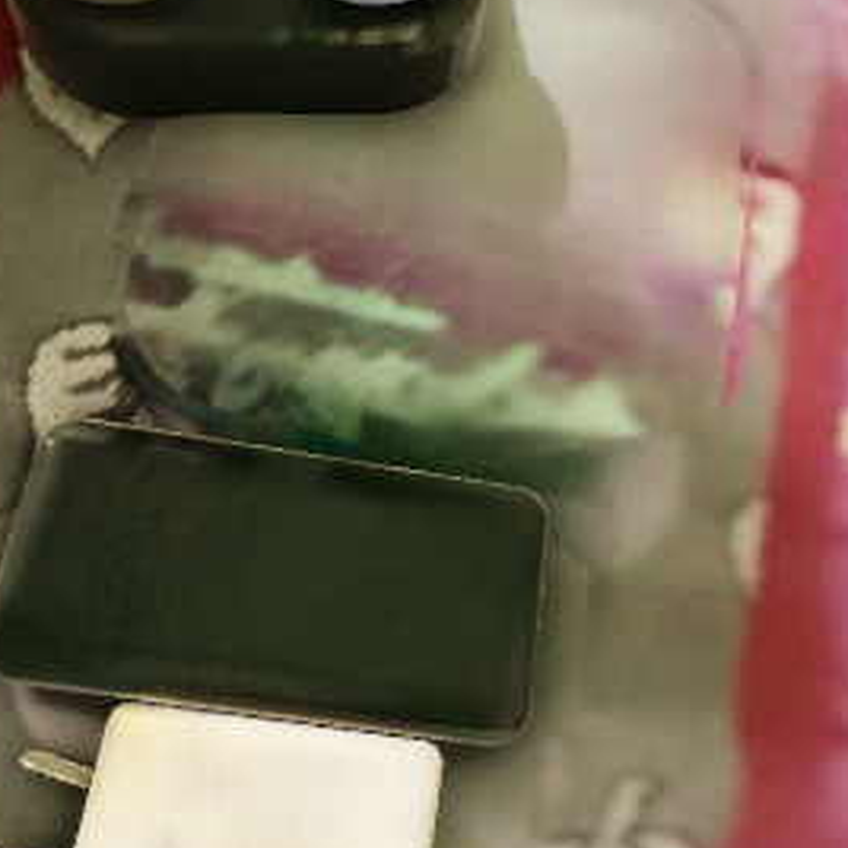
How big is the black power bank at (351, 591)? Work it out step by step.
Actual size ~ 12.6 cm
Edges: (6, 545), (539, 616)
Apparent size = sqrt((539 - 6)**2 + (616 - 545)**2) = 538 px
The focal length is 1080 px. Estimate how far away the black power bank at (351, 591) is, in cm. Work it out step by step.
Depth = focal length * actual size / apparent size = 1080 * 12.6 / 538 = 25.3 cm
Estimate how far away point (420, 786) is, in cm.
23.8
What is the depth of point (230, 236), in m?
0.304
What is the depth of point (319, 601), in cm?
25.7
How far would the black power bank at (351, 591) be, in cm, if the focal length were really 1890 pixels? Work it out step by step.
Depth = focal length * actual size / apparent size = 1890 * 12.6 / 538 = 44.3 cm
